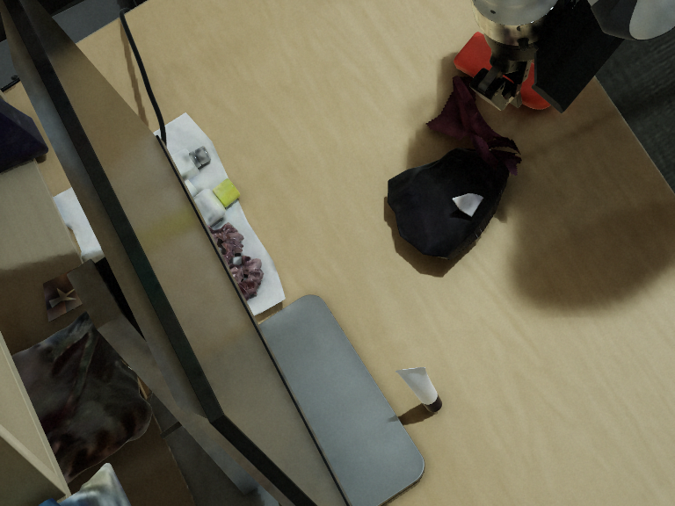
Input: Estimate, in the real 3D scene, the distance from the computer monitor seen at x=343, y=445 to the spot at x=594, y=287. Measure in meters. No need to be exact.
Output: That's roughly 0.3 metres.
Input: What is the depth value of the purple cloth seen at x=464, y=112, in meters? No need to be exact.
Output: The purple cloth seen at x=464, y=112 sits about 2.6 metres away.
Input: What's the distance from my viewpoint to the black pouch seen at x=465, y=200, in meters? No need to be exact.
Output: Approximately 2.5 metres.
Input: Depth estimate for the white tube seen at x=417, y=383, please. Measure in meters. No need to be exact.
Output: It's roughly 2.4 metres from the lens.
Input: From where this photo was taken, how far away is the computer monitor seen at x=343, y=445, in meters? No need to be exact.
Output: The camera is 2.5 metres from the computer monitor seen at x=343, y=445.
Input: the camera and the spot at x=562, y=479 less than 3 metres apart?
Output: Yep.
